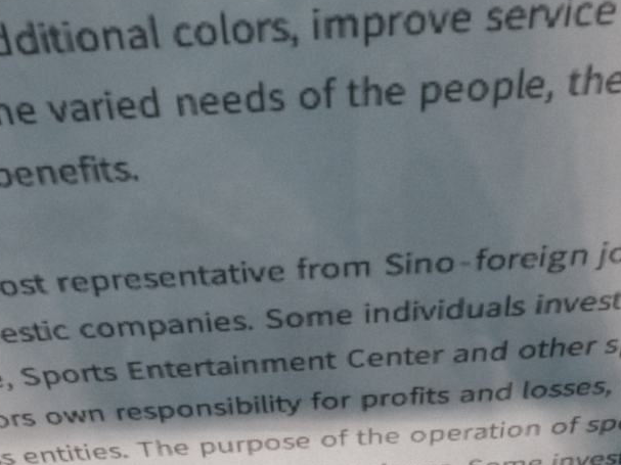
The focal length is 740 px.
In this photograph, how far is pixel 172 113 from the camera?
2.60 inches

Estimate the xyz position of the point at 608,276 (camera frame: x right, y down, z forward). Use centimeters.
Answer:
(3.1, 0.5, 7.8)

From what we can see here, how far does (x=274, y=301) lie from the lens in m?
0.078

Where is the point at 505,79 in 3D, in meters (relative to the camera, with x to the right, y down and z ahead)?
(0.017, -0.014, 0.065)

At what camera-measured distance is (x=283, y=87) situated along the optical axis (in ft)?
0.214

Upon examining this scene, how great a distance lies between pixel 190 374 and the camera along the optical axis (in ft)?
0.274

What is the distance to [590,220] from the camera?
0.242 feet

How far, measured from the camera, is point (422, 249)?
0.246 ft

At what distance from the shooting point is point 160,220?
72 mm

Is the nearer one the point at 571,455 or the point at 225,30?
the point at 225,30

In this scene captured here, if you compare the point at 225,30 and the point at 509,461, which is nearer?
the point at 225,30

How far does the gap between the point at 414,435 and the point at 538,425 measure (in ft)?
0.049

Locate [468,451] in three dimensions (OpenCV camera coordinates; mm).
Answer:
(20, 27, 92)

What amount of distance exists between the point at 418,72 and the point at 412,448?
4.9cm

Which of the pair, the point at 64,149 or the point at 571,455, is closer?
the point at 64,149

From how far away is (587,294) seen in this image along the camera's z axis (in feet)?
0.259

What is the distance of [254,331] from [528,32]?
0.136 feet

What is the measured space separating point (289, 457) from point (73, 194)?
4.3 centimetres

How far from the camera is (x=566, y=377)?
3.37 inches
